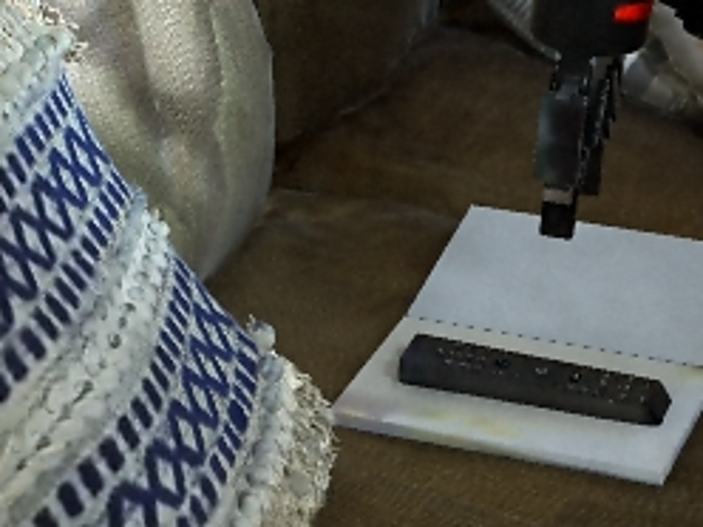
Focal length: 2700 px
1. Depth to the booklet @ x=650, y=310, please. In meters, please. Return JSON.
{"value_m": 1.91}
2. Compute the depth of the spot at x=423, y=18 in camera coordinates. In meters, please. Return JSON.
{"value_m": 2.38}
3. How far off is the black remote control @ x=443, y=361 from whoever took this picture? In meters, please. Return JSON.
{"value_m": 1.81}
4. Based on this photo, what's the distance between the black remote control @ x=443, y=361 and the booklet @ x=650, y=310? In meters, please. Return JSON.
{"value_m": 0.18}
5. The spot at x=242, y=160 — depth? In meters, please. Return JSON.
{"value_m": 1.95}
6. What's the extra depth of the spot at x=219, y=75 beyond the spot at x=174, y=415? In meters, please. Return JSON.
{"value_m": 0.41}
